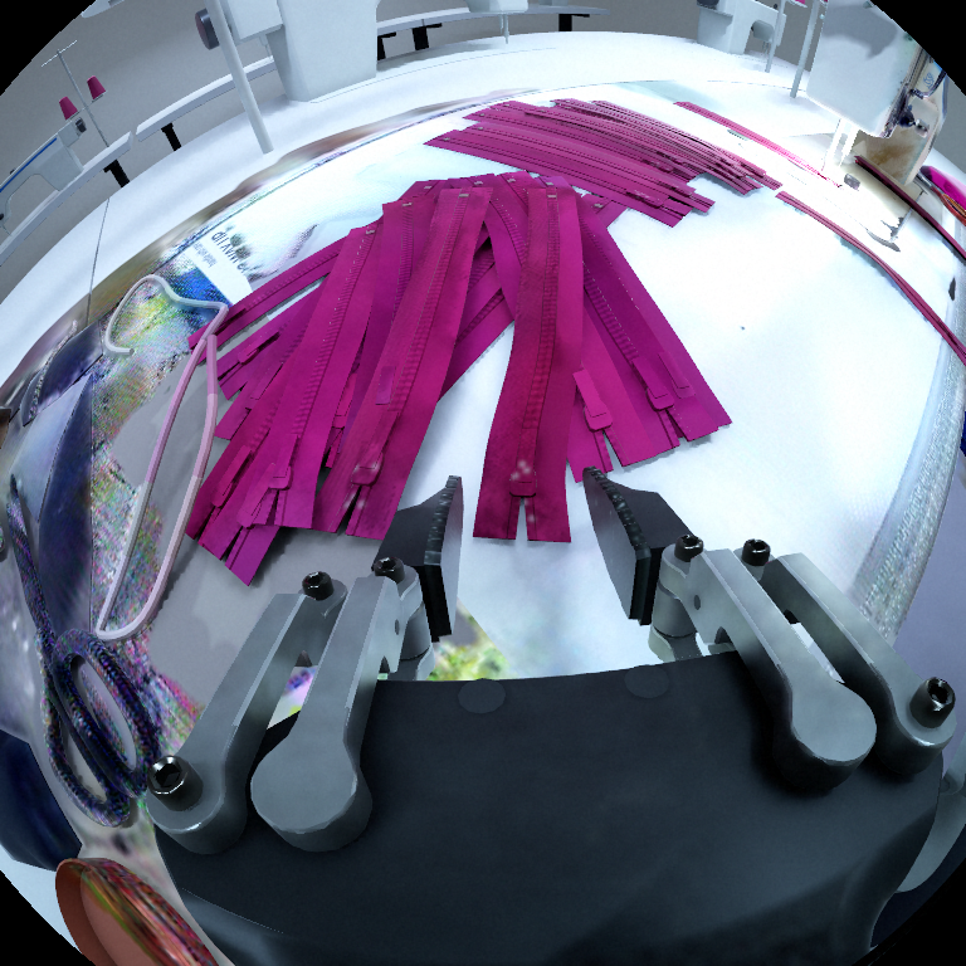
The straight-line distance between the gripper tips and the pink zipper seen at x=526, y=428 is 0.030m.
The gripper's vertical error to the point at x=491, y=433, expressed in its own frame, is 0.010m up.
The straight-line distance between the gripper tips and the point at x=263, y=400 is 0.121m.
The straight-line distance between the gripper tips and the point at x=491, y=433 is 0.031m.
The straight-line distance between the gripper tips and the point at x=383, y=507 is 0.049m.
